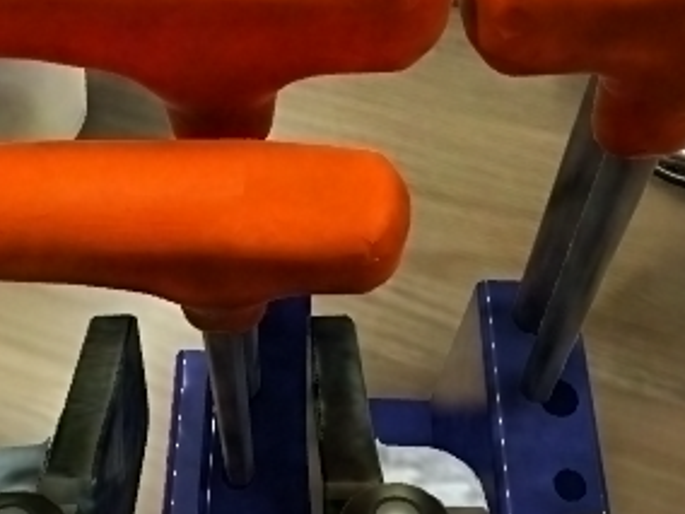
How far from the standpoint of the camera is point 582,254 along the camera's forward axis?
0.170 meters

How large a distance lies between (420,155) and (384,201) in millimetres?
257

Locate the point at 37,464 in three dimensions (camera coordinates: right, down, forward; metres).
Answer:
(-0.037, 0.025, 0.107)

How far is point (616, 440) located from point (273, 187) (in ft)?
0.761

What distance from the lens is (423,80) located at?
0.385 metres

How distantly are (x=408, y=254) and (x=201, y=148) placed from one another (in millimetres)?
232

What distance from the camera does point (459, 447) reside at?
25.6 cm

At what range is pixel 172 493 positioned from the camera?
25.1cm

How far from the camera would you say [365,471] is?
0.105m

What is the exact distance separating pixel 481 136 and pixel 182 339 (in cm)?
14.6

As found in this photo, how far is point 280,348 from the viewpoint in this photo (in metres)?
0.224

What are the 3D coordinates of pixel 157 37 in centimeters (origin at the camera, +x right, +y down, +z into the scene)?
(-2.2, -2.6, 10.6)

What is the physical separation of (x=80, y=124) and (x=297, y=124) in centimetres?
8.6

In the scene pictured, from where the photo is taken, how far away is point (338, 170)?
0.366ft

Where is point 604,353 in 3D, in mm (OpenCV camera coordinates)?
(90, 33, 324)

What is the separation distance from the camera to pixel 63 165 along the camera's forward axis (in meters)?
0.109

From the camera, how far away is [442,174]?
1.181ft
